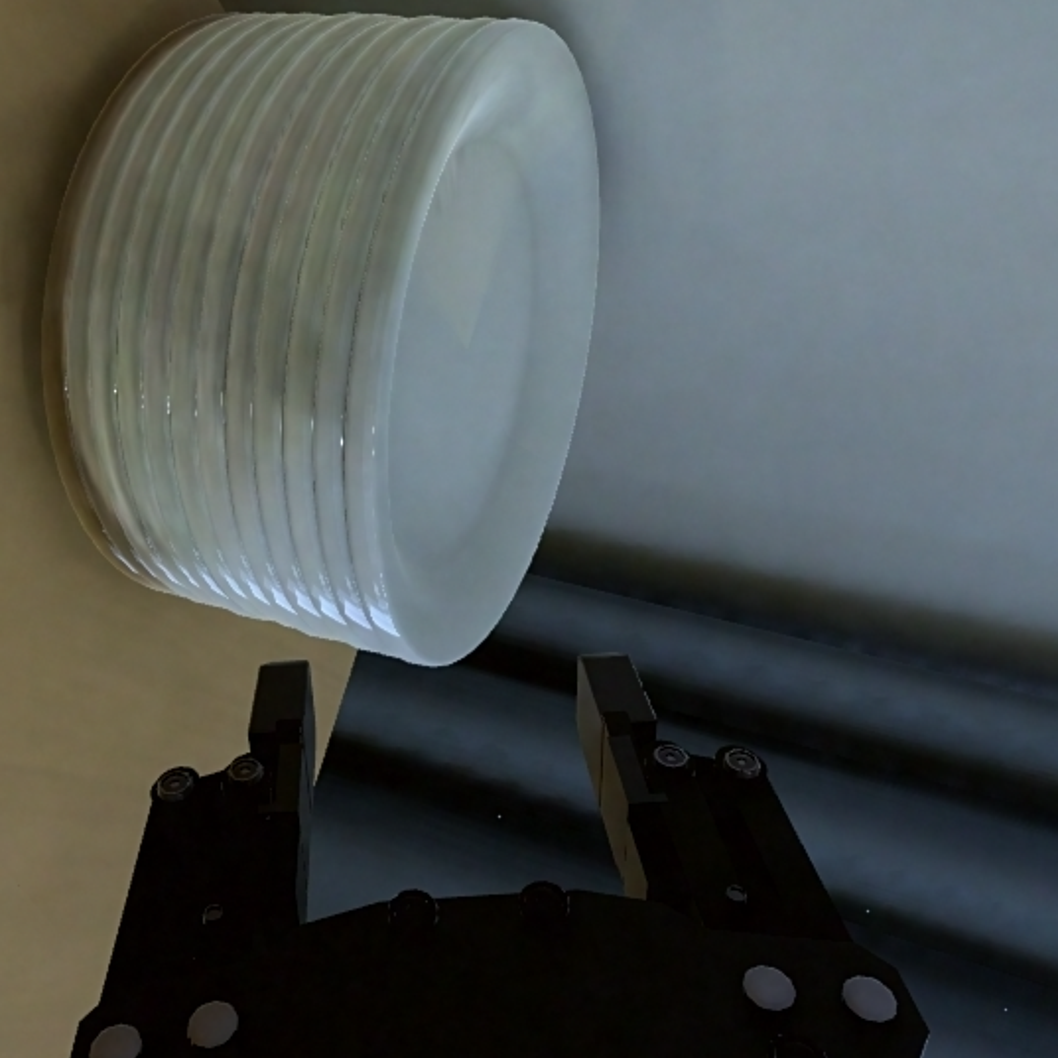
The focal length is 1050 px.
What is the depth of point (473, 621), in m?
0.350
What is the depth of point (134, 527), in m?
0.300
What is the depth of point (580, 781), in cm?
75.7
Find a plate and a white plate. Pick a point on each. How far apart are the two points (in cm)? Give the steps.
Plate: pixel (85, 164), depth ~ 28.2 cm
White plate: pixel (469, 381), depth ~ 34.7 cm
Offset across the image ~ 12.1 cm
Depth offset = 34.7 - 28.2 = 6.5 cm
Straight-line distance = sqrt(offset across the image**2 + depth offset**2) = sqrt(12.1**2 + 6.5**2) = 13.7 cm
